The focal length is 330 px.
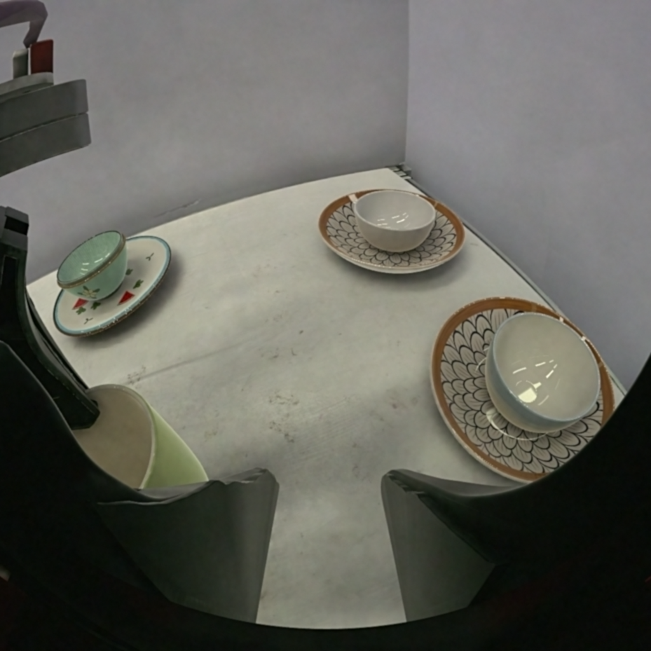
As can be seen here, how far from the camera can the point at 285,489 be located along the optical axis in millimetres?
248

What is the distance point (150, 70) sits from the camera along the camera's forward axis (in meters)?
0.372

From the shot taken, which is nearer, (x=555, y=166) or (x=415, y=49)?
(x=555, y=166)

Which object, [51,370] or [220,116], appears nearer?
[51,370]

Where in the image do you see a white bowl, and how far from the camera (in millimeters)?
[529, 379], 281 millimeters

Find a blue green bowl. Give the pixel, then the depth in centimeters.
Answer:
(100, 246), 40.8 centimeters

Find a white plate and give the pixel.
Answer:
(94, 314)

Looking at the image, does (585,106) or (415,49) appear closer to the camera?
(585,106)

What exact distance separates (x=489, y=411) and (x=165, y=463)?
26.9 centimetres

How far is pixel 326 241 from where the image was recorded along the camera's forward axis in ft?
1.308

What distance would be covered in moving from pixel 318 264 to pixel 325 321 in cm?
10.3

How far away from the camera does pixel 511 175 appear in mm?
415

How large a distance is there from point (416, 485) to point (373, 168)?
2.360 feet

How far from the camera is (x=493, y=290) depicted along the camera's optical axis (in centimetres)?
38.3

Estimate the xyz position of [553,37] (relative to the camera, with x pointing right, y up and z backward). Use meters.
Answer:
(0.288, 0.363, -0.220)

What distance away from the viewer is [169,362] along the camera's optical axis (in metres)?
0.341

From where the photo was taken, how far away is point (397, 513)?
0.301 feet

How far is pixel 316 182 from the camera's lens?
60.4 cm

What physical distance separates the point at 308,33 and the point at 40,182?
1.871 ft

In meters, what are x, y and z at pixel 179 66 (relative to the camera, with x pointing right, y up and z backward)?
(-0.247, 0.438, -0.389)
